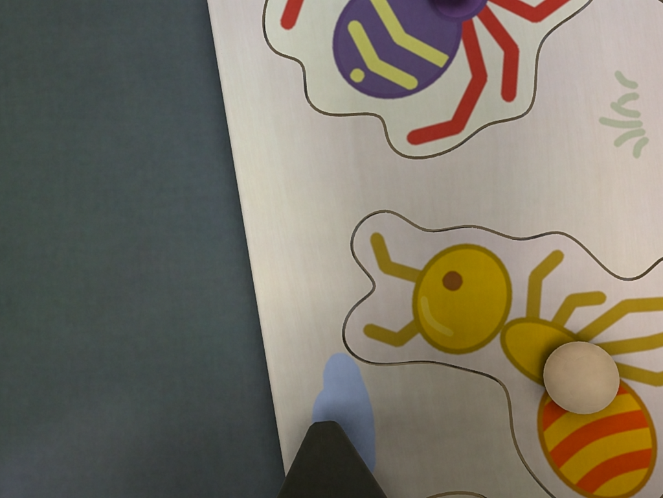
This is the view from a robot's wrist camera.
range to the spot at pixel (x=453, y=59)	12.9 cm
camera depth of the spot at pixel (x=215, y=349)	13.0 cm
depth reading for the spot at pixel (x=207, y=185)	13.3 cm
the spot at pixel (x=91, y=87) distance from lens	13.4 cm
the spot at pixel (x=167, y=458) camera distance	12.8 cm
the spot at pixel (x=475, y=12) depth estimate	13.0 cm
